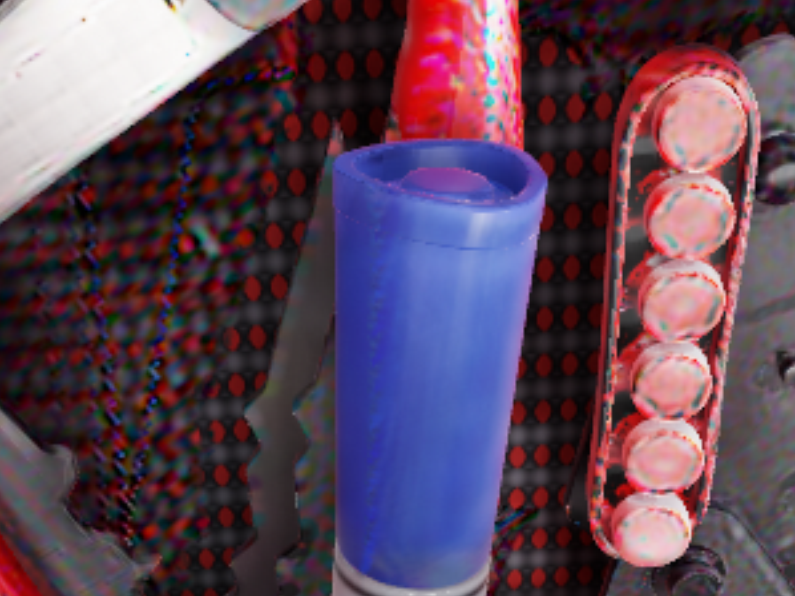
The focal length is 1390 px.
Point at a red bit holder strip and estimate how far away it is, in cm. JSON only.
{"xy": [674, 421], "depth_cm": 13.3}
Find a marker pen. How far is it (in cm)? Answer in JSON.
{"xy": [434, 352], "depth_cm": 11.6}
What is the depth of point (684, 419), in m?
0.13
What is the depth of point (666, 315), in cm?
12.8
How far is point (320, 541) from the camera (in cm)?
15.0
